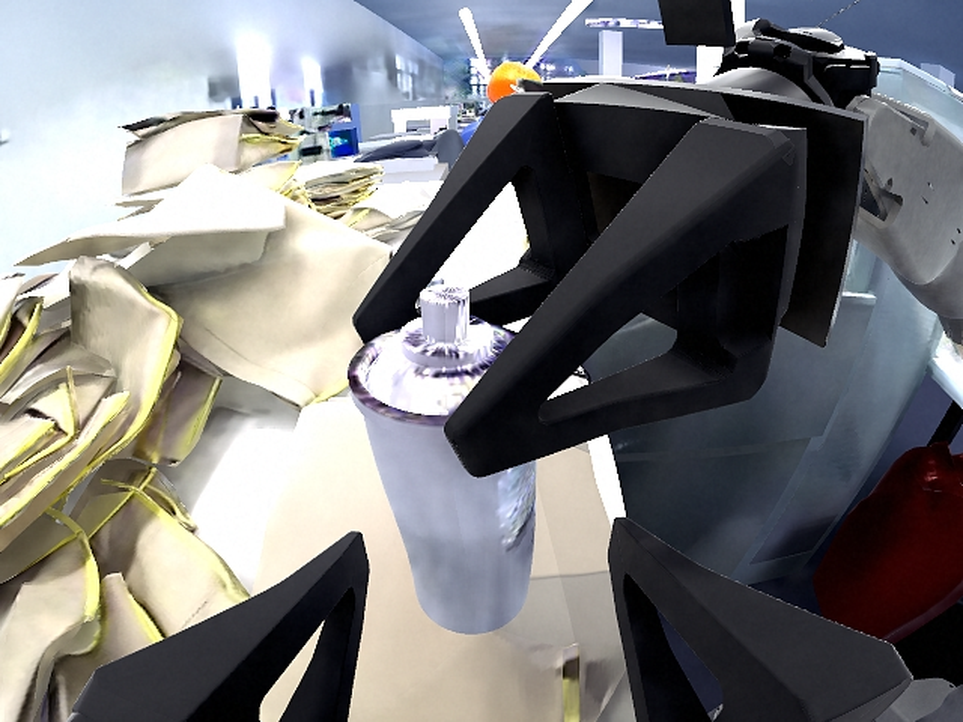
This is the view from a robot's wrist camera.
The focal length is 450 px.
Give the vertical distance between the gripper's pointing direction and pixel (82, 540) in the hand-mounted camera view. Answer in millimeters.
down by 147 mm
What is the Euclidean distance from the gripper fingertips to pixel (590, 491)? Answer in millimeters.
302 mm
Is pixel (142, 321) less than 200 mm from the gripper's fingertips?
no
Left of the end effector or right of it, where's pixel (82, 540)?
left
What is the remaining forward travel for the fingers to reach pixel (82, 540)? Answer in millimeters.
99 mm
